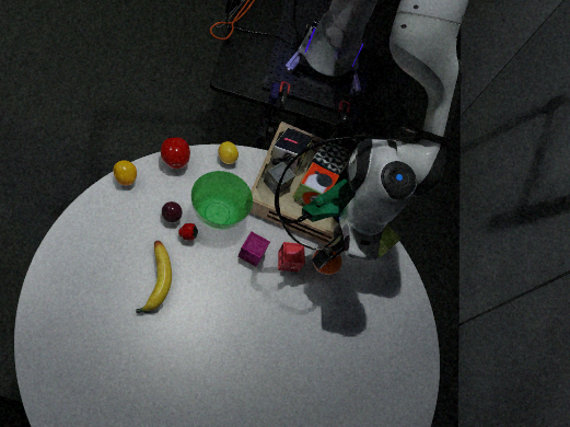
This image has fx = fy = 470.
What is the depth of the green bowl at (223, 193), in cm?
113.7
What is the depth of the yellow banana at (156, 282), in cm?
113.0
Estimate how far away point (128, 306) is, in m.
1.07
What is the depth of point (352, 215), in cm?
92.9
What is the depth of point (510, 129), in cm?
205.7
